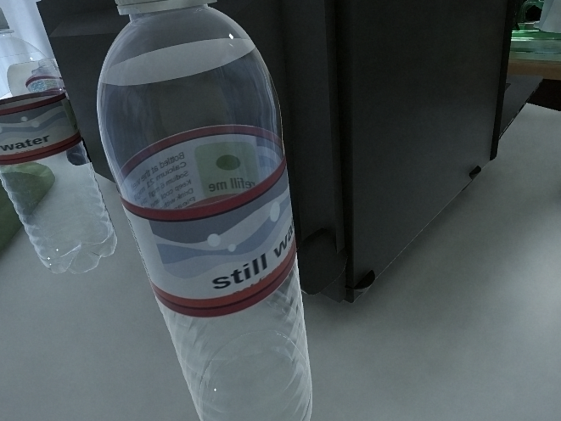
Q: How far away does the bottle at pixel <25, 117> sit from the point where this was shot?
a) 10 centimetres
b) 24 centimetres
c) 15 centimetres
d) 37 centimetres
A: b) 24 centimetres
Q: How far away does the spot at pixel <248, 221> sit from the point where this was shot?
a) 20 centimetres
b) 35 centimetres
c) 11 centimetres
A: c) 11 centimetres
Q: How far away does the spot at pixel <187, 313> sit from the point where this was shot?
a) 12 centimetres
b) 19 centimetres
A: a) 12 centimetres
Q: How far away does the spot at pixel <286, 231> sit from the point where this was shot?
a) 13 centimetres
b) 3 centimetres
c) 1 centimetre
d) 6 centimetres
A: a) 13 centimetres
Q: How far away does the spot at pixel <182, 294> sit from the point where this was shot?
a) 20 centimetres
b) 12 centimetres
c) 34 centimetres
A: b) 12 centimetres
